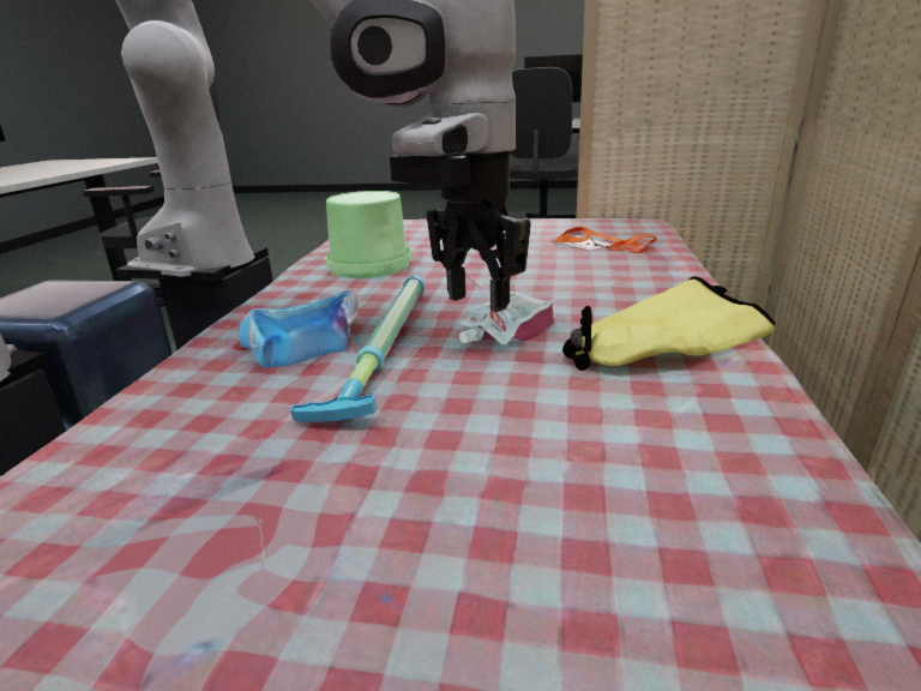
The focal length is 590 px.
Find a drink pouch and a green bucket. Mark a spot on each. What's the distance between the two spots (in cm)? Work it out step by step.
Drink pouch: at (517, 322), depth ~ 70.2 cm
Green bucket: at (366, 221), depth ~ 94.4 cm
Difference in the image plane ~ 27.9 cm
Depth difference = 94.4 - 70.2 = 24.2 cm
Straight-line distance = sqrt(difference in the image plane**2 + depth difference**2) = sqrt(27.9**2 + 24.2**2) = 36.9 cm
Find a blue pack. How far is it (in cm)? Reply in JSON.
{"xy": [292, 328], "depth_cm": 68.2}
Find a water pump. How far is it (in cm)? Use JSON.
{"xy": [411, 286], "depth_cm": 83.9}
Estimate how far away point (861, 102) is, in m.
1.01
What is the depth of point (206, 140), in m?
0.97
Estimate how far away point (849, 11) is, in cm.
105.6
